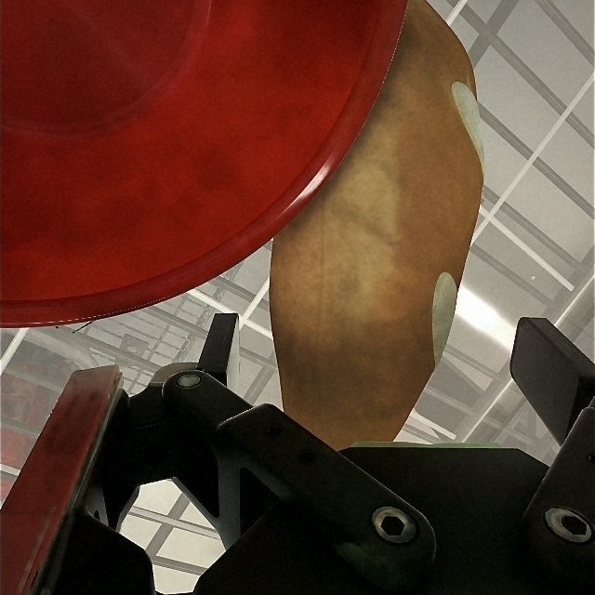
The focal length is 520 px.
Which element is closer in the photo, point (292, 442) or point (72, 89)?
point (292, 442)

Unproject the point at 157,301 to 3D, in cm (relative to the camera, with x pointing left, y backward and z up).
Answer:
(3.2, -11.7, -0.1)

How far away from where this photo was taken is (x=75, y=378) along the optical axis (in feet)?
0.35

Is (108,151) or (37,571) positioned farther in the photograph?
(108,151)

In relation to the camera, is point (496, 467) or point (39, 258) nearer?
point (496, 467)

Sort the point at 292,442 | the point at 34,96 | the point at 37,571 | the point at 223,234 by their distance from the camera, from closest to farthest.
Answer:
the point at 37,571
the point at 292,442
the point at 223,234
the point at 34,96

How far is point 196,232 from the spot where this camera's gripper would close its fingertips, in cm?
7.4

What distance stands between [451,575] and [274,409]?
0.134 feet

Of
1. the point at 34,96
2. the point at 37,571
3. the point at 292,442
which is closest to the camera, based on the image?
the point at 37,571

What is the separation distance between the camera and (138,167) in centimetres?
14.2

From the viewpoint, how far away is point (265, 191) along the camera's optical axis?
0.12 meters

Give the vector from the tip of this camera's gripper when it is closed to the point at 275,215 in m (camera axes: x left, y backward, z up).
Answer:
(0.030, 0.057, 0.027)

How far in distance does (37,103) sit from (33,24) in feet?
0.06

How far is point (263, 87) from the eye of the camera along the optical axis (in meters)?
0.14

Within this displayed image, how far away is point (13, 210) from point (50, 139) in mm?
25

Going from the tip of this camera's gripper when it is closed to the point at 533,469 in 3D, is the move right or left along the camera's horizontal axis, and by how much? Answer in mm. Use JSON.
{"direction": "right", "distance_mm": 18}

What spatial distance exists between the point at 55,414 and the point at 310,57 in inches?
3.87

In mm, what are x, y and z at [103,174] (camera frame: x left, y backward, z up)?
(53, -142, 34)

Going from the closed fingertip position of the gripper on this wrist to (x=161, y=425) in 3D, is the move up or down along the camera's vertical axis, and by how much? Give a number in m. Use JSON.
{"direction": "down", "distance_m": 0.019}

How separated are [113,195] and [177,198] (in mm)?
18

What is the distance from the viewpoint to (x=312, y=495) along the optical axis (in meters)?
0.08

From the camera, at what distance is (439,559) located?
7.6cm

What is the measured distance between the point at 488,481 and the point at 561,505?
0.01m

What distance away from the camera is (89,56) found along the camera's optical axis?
0.14 meters

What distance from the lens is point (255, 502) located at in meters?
0.10

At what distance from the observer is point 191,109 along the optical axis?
0.14 meters

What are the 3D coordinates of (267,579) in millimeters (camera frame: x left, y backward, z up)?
(4, -73, -40)
